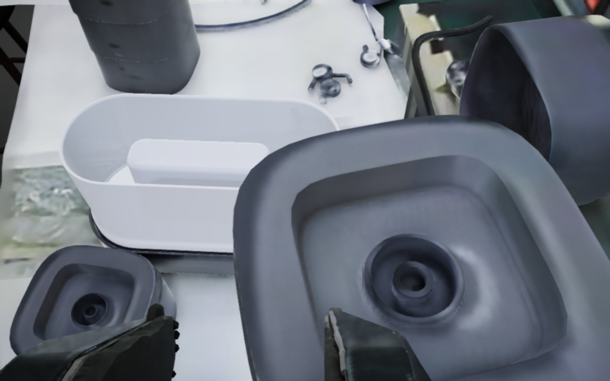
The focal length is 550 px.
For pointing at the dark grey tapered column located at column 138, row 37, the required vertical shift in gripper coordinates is up.
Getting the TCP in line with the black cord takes 3.5 in right and 1.4 in up.
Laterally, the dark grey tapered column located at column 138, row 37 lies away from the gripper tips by 4.8 in left.
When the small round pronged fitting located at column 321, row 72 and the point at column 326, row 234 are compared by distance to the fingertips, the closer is the point at column 326, row 234.
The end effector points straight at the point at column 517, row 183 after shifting 2.3 in right and 0.4 in up.
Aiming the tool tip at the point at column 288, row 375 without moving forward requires 0.2 in right and 0.7 in down.
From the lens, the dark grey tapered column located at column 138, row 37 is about 16.9 in away.
